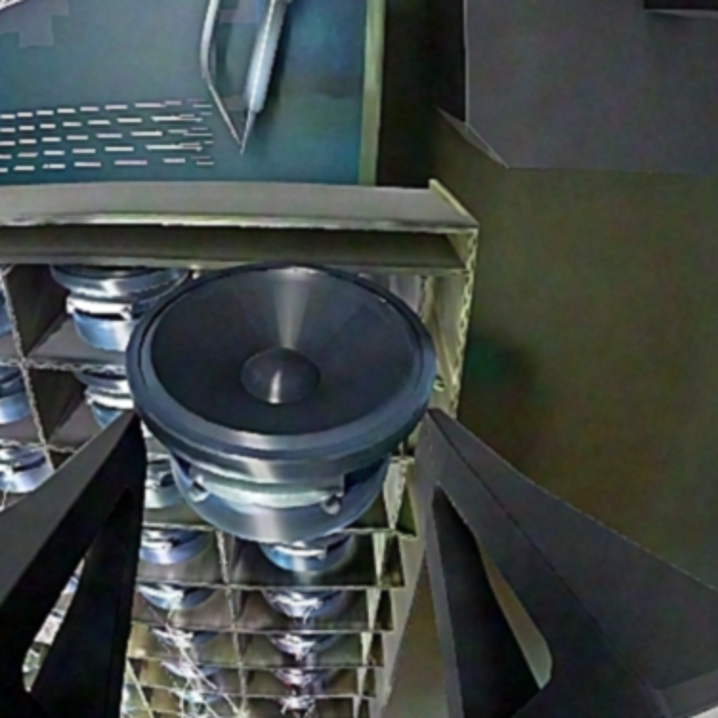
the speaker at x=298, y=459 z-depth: 8.8 centimeters
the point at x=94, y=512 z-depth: 7.7 centimeters
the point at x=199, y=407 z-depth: 9.6 centimeters
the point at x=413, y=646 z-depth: 175.3 centimeters
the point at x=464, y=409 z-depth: 124.7 centimeters
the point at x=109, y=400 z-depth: 20.7 centimeters
